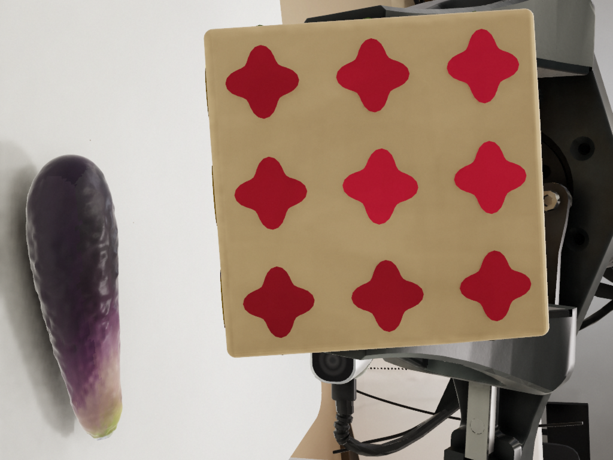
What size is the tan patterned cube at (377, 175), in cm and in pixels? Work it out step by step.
True span: about 5.6 cm
Edges: (367, 17), (388, 348)
Span in the image = sqrt((388 - 367)^2 + (348 - 17)^2) = 332 px
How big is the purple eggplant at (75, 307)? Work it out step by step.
True span: about 14.8 cm
Edges: (68, 154), (81, 427)
Span in the image = sqrt((81 - 68)^2 + (427 - 154)^2) = 273 px
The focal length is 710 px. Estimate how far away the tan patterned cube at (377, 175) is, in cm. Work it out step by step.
Depth = focal length * true span / span in the image = 710 * 5.6 / 332 = 12.0 cm
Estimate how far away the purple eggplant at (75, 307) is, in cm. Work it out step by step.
Depth = focal length * true span / span in the image = 710 * 14.8 / 273 = 38.5 cm
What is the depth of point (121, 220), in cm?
46.0
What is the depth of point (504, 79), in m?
0.119
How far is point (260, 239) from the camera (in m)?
0.120
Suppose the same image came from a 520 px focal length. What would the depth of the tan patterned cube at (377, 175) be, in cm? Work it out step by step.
Depth = focal length * true span / span in the image = 520 * 5.6 / 332 = 8.8 cm
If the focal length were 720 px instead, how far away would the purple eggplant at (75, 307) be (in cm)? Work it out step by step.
Depth = focal length * true span / span in the image = 720 * 14.8 / 273 = 39.0 cm
